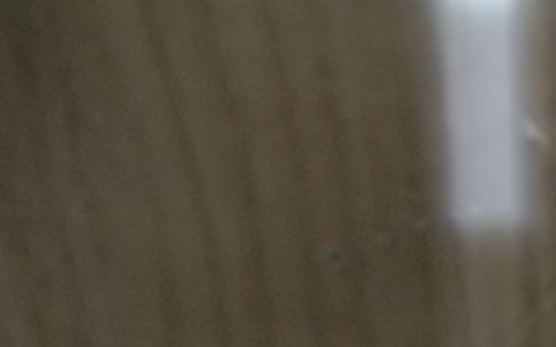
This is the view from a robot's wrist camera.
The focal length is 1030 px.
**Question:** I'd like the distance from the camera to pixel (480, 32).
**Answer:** 152 millimeters

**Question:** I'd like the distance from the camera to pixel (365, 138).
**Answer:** 159 millimeters

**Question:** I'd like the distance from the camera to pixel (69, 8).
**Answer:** 148 millimeters

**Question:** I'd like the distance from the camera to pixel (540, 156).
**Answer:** 161 millimeters

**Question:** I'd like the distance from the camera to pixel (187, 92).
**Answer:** 154 millimeters

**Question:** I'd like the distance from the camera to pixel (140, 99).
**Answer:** 155 millimeters

